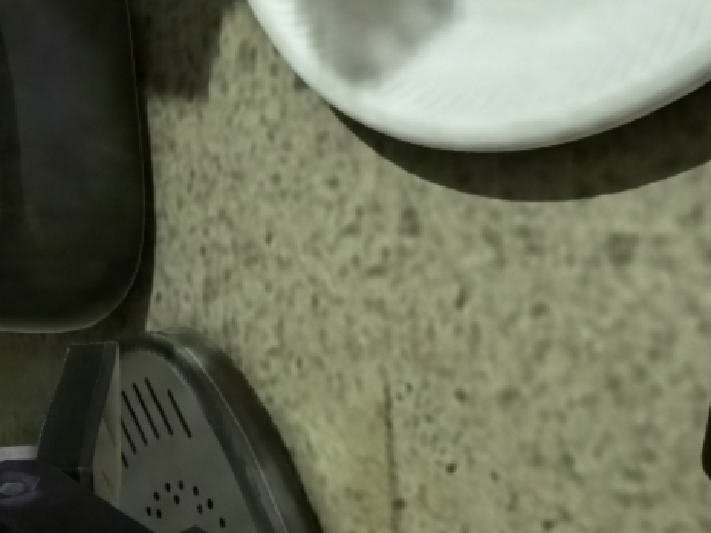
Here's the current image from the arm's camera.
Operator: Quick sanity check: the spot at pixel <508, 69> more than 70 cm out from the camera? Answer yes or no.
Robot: no
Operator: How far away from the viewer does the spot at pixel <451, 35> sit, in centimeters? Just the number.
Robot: 29.8
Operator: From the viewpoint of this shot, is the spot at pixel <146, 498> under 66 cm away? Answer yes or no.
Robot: yes
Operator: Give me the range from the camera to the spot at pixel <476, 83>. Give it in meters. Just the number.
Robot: 0.283
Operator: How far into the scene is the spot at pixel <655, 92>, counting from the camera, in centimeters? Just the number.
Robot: 24.8
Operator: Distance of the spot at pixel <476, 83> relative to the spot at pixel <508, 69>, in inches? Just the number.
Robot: 0.4
